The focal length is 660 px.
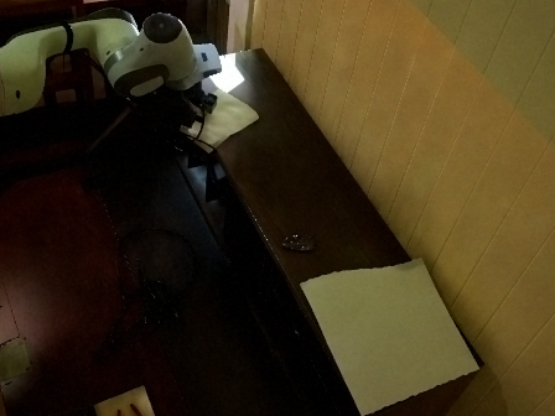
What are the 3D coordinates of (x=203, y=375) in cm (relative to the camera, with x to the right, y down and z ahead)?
(-15.9, 36.3, 143.0)

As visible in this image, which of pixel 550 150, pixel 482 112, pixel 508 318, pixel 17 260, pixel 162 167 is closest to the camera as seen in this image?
pixel 550 150

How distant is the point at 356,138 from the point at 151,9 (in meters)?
0.949

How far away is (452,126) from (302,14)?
1.863 feet

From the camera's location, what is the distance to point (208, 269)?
5.271 ft

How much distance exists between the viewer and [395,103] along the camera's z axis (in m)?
1.322

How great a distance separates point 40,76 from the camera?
1152mm

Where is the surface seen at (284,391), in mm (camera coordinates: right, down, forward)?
(15, 398, 1427)

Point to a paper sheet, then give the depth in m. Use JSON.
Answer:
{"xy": [409, 328], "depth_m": 1.266}

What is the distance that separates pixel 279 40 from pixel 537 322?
98.9 cm

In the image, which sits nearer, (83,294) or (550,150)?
(550,150)

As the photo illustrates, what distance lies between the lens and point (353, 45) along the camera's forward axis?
4.617 feet

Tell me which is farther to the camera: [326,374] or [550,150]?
[326,374]

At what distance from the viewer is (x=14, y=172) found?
241.1 cm

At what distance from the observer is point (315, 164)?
1521mm

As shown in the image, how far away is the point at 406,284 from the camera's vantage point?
4.369ft

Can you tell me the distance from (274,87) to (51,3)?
69.5 cm

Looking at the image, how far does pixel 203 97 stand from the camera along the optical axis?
1464 mm
